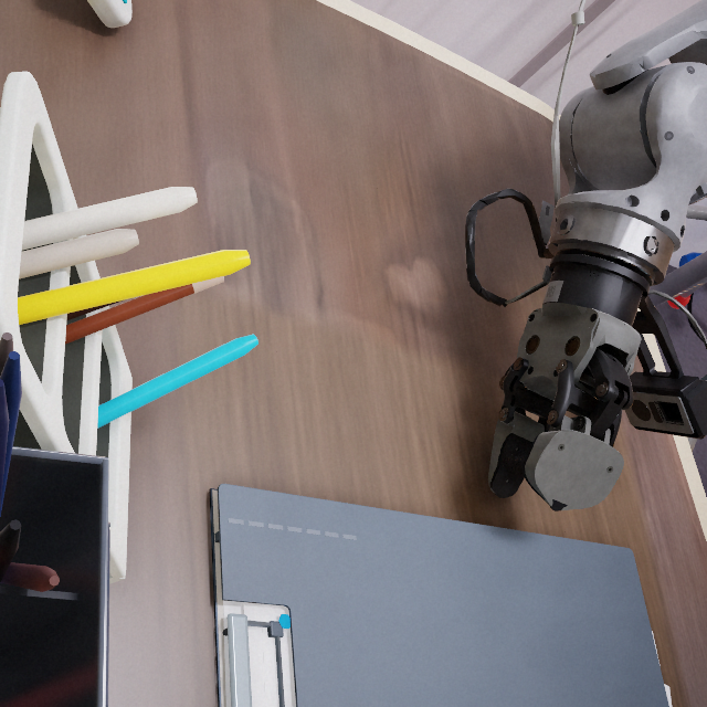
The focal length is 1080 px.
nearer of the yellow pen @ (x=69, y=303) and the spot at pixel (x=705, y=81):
yellow pen @ (x=69, y=303)
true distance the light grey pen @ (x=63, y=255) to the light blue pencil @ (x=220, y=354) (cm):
14.0
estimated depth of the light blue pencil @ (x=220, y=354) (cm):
50.5
